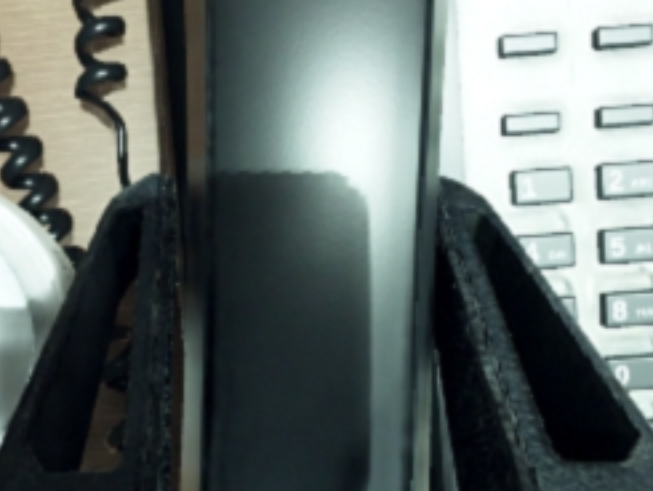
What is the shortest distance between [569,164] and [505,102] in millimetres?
21

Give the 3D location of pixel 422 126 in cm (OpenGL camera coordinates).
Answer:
(1.1, 1.4, -10.2)

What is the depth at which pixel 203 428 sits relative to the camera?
0.335ft

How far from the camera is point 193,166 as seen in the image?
0.356ft

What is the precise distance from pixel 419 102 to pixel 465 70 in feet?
0.331

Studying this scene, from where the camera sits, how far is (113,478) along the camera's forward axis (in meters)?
0.074

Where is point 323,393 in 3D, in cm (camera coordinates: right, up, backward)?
(0.0, -1.8, -10.1)

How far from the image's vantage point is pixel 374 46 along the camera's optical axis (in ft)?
0.332

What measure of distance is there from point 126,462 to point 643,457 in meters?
0.050

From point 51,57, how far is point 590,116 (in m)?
0.150

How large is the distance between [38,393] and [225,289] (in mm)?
27

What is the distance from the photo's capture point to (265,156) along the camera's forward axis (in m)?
0.100

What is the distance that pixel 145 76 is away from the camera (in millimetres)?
241

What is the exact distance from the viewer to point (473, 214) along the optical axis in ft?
0.376

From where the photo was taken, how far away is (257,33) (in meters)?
0.101

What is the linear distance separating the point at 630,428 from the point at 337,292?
1.40 inches

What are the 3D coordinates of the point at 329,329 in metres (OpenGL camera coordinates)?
(0.000, -0.010, -0.101)

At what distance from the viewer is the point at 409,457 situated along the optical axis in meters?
0.104
